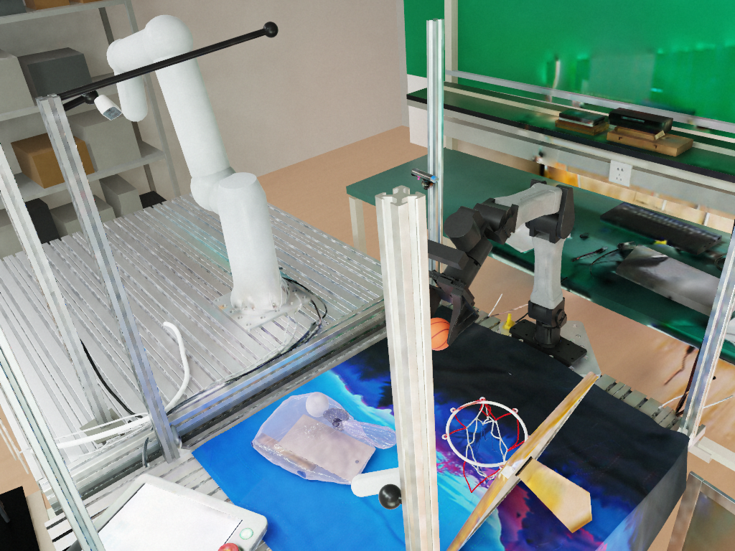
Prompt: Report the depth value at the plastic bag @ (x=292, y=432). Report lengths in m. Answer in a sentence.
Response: The camera is separated from the plastic bag @ (x=292, y=432) by 1.38 m.

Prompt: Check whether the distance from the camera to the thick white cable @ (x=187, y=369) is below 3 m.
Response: Yes.

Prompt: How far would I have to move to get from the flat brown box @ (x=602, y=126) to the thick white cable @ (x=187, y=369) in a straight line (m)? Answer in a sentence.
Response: The Euclidean distance from the flat brown box @ (x=602, y=126) to the thick white cable @ (x=187, y=369) measures 1.56 m.

